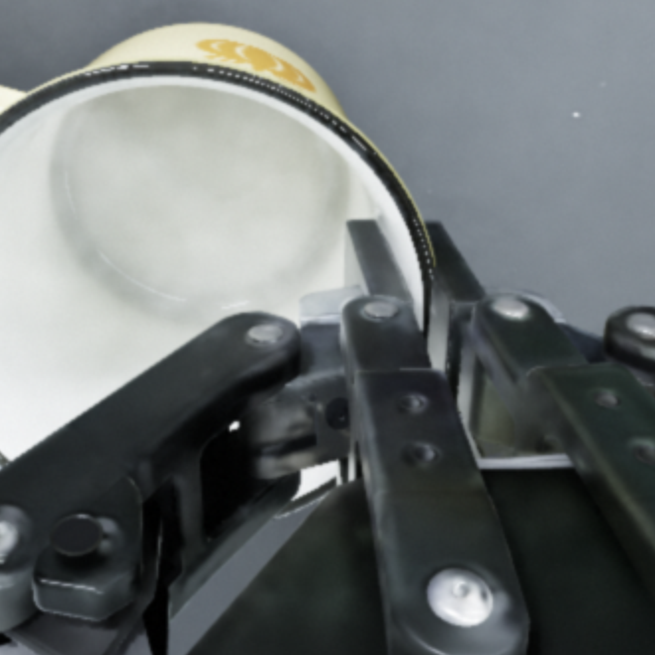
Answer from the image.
<question>Which is further into the scene, point column 363, row 177 or point column 469, row 95? Tell me briefly.</question>
<answer>Point column 469, row 95, by depth.</answer>
<question>distance from point column 398, row 12 to point column 614, row 101? Tell me briefly.</question>
<answer>Straight line: 7.6 cm.</answer>
<question>Need depth of point column 398, row 12 from the camera. Answer in a sentence.</question>
<answer>Point column 398, row 12 sits about 23.5 cm away.</answer>
<question>Calculate the distance from point column 584, row 181 to point column 473, row 440. Tell me briefly.</question>
<answer>approx 16.1 cm</answer>
